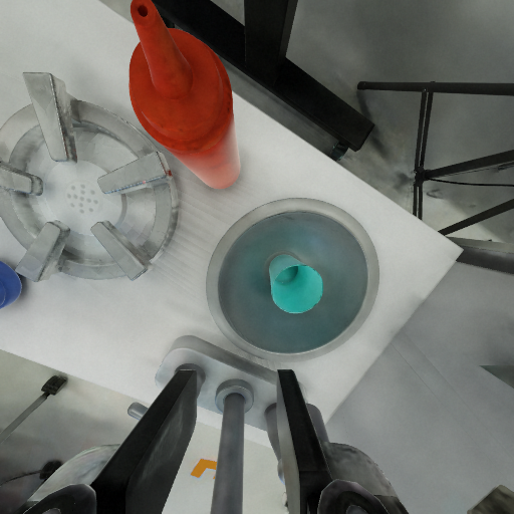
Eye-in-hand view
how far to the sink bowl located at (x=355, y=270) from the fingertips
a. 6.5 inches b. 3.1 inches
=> a
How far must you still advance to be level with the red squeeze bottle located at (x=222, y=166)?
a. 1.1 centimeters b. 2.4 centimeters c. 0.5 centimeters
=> b
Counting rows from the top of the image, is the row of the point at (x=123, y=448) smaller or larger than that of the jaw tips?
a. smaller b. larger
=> b
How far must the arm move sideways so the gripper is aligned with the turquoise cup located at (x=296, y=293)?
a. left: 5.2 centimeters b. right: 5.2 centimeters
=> b
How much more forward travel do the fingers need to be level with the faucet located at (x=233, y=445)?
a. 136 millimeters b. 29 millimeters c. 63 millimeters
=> c
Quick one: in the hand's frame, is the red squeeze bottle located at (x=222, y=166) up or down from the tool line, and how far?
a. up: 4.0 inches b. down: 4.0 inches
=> a
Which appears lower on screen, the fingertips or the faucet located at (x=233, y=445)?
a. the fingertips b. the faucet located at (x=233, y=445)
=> b
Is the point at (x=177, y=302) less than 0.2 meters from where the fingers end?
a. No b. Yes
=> b
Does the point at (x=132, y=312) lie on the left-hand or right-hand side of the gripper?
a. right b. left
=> b
